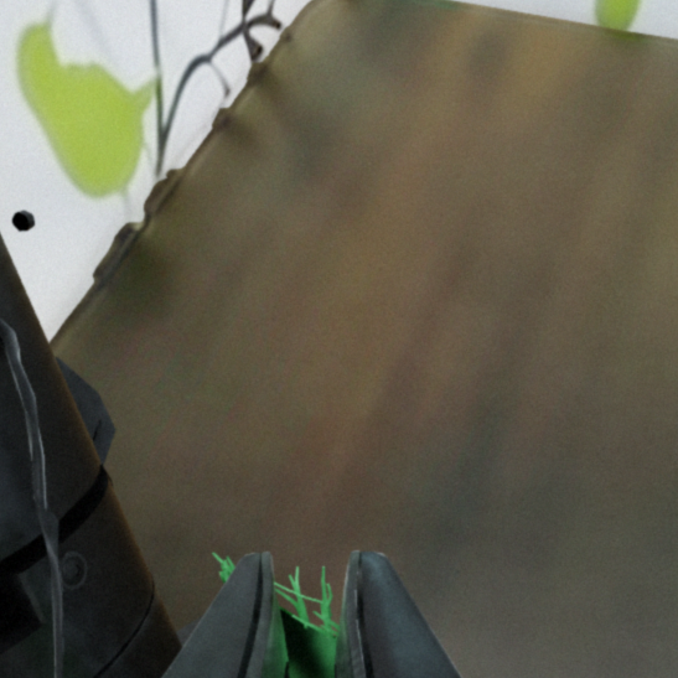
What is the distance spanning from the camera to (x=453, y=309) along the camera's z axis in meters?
0.339

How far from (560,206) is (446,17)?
0.145m

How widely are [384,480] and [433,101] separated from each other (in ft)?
0.662

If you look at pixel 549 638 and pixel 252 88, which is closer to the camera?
pixel 549 638

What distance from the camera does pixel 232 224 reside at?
1.239 feet

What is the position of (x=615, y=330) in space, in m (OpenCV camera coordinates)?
(0.106, -0.003, 0.325)

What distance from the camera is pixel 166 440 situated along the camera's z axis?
0.316 metres

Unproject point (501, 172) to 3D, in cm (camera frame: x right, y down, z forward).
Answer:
(7.2, -7.4, 38.0)

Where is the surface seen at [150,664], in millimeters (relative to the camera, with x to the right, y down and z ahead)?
(-30, 52, 134)

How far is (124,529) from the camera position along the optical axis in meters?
0.139

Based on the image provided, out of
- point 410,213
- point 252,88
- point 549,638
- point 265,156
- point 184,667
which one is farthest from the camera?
point 252,88

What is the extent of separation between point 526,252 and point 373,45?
0.158m

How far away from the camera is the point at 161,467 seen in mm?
310

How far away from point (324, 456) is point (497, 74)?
221 millimetres

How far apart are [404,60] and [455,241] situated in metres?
0.124

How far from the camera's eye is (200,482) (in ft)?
0.999

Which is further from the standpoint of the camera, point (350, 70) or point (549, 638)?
point (350, 70)

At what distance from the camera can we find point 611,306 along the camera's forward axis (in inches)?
13.06

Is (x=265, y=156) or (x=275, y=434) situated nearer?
(x=275, y=434)

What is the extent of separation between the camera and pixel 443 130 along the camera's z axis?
0.400 meters

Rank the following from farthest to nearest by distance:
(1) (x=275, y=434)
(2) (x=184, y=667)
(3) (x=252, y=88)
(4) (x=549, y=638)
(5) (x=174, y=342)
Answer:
(3) (x=252, y=88), (5) (x=174, y=342), (1) (x=275, y=434), (4) (x=549, y=638), (2) (x=184, y=667)

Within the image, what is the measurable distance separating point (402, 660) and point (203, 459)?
24.5cm

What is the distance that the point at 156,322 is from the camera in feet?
1.147
